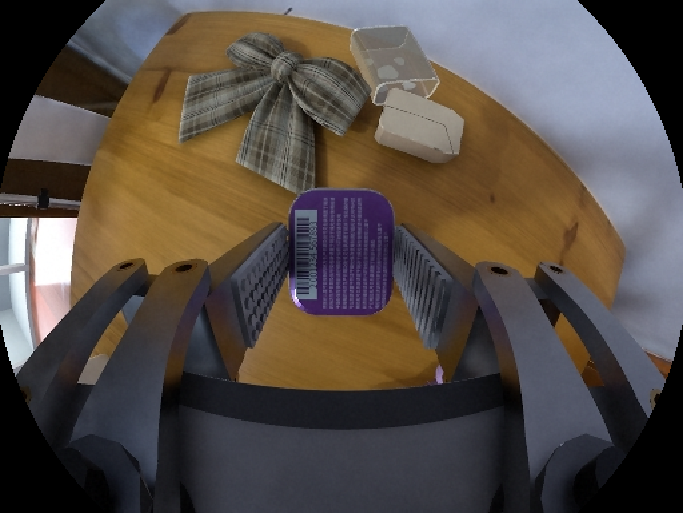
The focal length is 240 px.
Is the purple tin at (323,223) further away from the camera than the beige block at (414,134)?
no
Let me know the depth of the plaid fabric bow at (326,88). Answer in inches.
4.8 inches
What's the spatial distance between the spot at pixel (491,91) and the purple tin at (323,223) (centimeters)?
19.7 centimeters
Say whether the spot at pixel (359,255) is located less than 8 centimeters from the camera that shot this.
no
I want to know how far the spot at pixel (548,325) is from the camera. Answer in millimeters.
24 millimeters
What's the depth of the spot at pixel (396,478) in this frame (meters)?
0.013 meters
